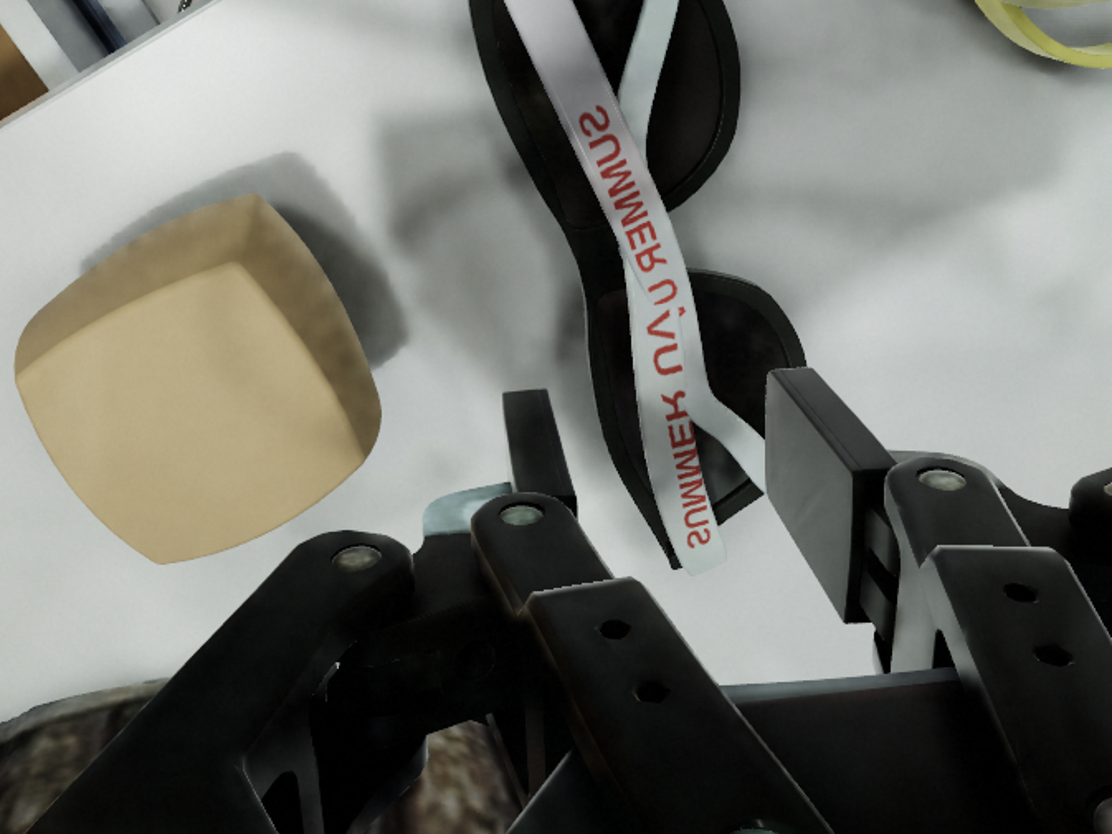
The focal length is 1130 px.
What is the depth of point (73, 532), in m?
0.261
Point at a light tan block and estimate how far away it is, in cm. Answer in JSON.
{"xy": [161, 415], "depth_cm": 19.1}
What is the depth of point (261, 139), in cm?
22.9
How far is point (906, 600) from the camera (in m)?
0.118
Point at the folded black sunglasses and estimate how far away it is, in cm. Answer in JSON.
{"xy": [684, 400], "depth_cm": 23.0}
